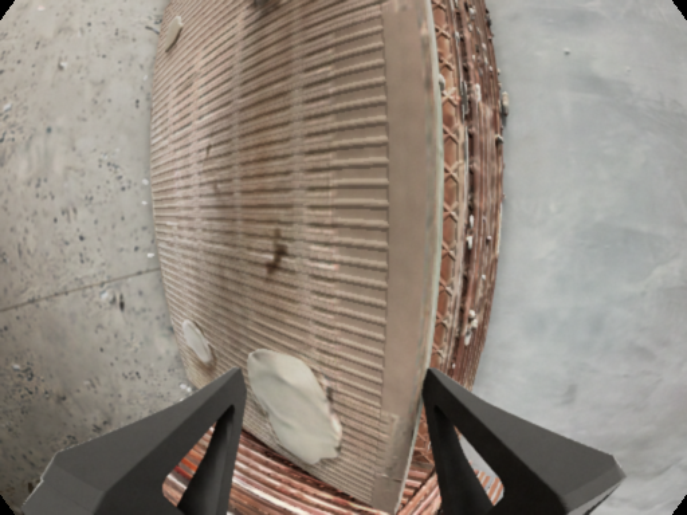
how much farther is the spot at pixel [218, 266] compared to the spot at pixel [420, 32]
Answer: 0.094 m
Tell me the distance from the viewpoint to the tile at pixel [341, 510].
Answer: 0.172 m
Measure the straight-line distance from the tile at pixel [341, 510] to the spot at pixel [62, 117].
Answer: 0.401 m
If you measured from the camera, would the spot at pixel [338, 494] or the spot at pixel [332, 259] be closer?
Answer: the spot at pixel [332, 259]
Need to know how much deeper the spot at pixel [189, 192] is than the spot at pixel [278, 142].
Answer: 0.055 m
